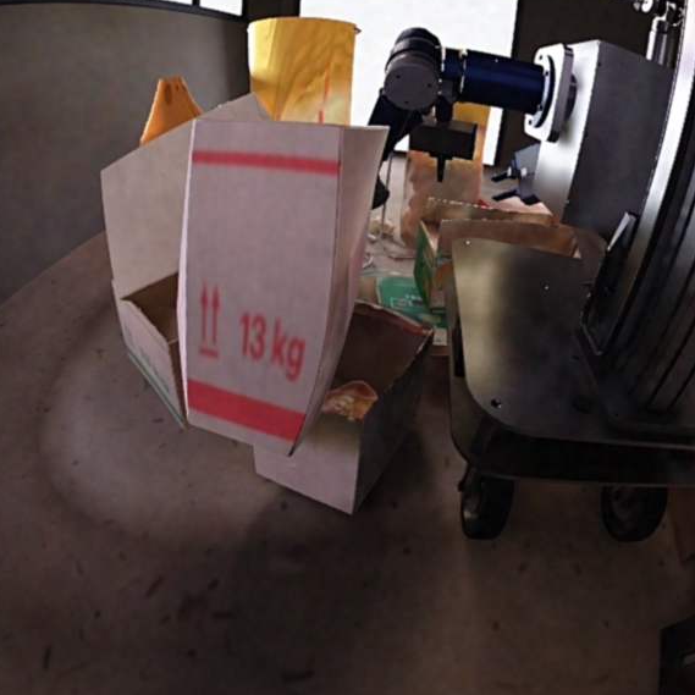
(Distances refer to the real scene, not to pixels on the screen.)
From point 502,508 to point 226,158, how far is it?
57.5cm

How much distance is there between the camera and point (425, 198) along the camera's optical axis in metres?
1.46

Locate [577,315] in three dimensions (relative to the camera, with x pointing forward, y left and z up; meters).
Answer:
(0.598, -0.380, 0.054)

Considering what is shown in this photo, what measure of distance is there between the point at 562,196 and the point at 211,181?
45.1 cm

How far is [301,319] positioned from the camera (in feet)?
1.13

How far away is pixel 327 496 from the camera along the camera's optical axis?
0.67m

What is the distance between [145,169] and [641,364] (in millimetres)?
864

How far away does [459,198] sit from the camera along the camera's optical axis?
1428 mm

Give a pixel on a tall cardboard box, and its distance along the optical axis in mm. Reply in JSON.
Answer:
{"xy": [259, 176], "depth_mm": 305}

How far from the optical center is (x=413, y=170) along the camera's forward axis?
4.696ft

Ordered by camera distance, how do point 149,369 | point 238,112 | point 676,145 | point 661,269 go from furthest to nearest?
point 149,369 > point 238,112 > point 661,269 > point 676,145

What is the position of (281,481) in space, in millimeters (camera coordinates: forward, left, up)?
(710, 122, -246)

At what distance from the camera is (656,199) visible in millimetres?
344

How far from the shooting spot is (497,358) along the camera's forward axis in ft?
1.63

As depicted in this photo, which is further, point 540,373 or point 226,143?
point 540,373

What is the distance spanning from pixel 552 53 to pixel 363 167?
0.36 m

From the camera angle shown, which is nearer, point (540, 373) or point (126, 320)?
point (540, 373)

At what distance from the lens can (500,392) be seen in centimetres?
44.5
